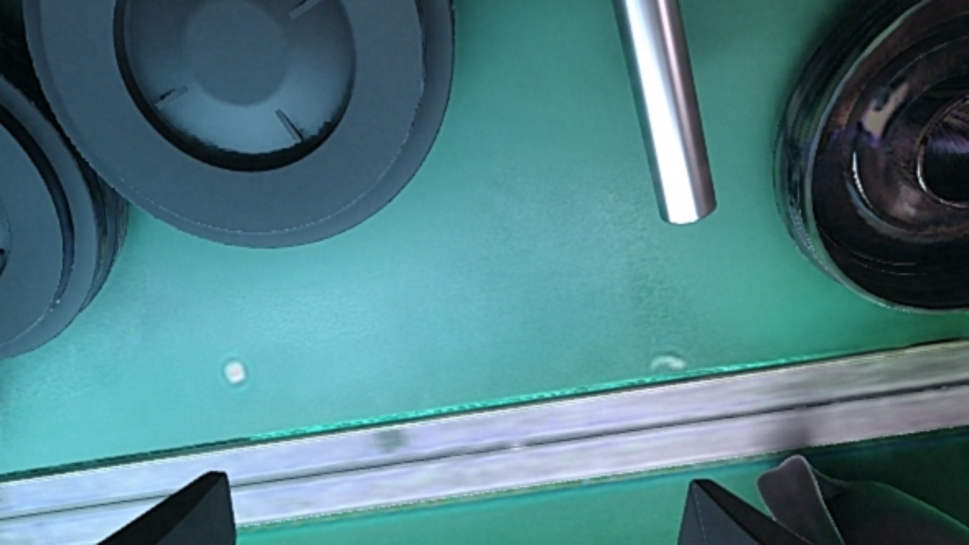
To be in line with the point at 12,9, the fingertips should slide 15.9 cm left.
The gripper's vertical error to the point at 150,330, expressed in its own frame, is 8.2 cm down.
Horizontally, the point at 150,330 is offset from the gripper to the left.
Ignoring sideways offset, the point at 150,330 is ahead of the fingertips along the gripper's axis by 20.4 cm.
